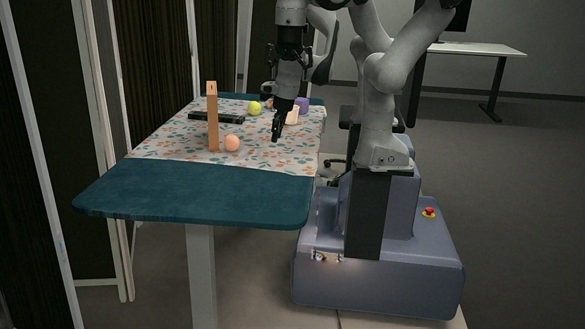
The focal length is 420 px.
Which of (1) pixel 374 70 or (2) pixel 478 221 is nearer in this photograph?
(1) pixel 374 70

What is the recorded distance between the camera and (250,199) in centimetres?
128.5

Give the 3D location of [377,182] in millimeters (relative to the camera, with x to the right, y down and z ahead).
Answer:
(310, 64, 1521)

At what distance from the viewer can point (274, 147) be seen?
1682 mm

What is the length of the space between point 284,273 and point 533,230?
1.594 meters

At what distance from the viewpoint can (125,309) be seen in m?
1.839

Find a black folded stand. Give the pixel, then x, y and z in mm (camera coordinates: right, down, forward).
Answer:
(223, 118), at (-319, -212, 1922)

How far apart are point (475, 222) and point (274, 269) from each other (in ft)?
4.421

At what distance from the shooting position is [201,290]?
1.447 m

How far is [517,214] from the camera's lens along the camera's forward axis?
2733 mm

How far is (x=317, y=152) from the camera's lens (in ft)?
5.436

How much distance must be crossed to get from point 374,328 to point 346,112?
1.585 meters

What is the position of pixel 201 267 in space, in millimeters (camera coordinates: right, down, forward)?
(-307, 346, 1405)

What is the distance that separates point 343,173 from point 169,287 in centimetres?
147.8

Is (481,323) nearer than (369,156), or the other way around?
(369,156)

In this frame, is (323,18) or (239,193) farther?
(323,18)

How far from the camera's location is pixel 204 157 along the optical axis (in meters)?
1.563

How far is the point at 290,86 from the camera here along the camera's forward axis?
1.419m
